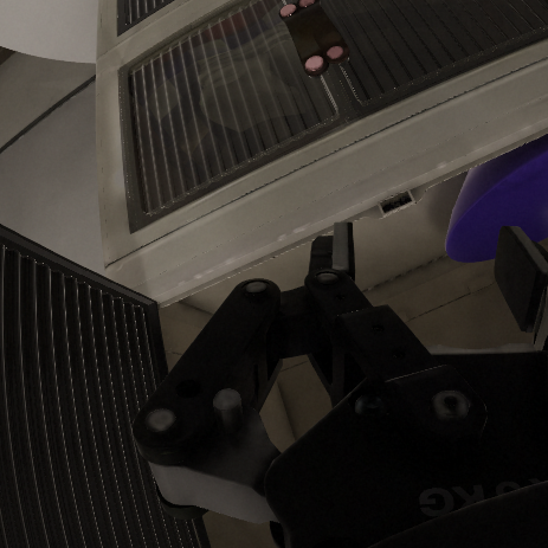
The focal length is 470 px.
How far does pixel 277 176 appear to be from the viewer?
12.76 inches

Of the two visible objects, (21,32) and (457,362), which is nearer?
(457,362)

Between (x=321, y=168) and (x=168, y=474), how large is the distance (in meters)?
0.260

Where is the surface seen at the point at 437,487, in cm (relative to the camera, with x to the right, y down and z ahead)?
(2.5, 3.4, 6.6)

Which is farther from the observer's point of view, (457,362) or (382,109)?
(382,109)

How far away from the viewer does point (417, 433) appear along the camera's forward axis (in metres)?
0.070

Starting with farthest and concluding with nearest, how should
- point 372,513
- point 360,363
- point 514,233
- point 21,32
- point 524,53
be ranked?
point 21,32 > point 524,53 > point 514,233 > point 360,363 > point 372,513

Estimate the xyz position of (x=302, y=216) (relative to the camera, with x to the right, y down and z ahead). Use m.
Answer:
(0.019, -0.038, 0.307)

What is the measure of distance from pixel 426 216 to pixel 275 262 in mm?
150

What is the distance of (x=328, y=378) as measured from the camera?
0.117 meters

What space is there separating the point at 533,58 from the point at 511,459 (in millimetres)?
303

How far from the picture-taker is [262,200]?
32.3cm

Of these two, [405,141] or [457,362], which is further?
[405,141]

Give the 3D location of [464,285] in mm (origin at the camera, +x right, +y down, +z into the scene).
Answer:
(224, 16, 523)

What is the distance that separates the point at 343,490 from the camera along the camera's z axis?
2.67 inches

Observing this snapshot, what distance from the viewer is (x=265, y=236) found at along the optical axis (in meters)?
0.314

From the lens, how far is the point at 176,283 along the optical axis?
333 mm

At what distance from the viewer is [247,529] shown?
0.376 meters

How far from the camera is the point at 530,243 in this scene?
0.137 meters

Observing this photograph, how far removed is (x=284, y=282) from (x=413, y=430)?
40.9cm

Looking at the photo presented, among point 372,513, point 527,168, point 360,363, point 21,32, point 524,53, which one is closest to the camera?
point 372,513

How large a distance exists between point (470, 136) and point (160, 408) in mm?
265

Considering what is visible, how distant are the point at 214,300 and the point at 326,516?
41.4cm
